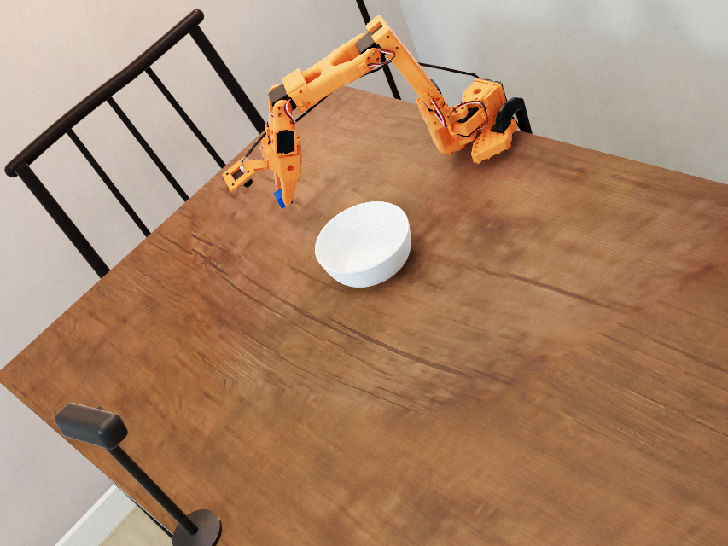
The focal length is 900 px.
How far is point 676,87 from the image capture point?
1.80 metres

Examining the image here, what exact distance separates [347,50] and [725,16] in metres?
0.80

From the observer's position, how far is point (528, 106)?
2.16 meters

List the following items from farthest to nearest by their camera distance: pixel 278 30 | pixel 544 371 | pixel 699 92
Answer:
pixel 278 30, pixel 699 92, pixel 544 371

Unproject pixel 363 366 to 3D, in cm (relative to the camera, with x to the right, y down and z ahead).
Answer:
(-0.1, 11.8, 113.4)

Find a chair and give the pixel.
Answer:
(87, 105)

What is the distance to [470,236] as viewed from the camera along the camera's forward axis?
1.23 metres

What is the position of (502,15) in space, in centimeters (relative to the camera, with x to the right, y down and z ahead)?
(30.8, -57.3, 199.4)

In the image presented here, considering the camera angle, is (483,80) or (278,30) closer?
(483,80)

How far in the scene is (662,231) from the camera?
1.12 metres

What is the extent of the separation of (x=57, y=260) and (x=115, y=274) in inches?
15.22

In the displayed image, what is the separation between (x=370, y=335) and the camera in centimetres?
116.5

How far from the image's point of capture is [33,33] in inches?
63.12

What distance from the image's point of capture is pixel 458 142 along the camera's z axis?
1303 millimetres

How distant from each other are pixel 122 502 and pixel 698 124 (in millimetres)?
1506

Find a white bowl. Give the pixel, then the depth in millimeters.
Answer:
[381,229], 1279 millimeters

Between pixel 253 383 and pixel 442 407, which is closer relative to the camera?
pixel 442 407

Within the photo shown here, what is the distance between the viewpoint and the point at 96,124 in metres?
1.74

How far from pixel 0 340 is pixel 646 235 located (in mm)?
1232
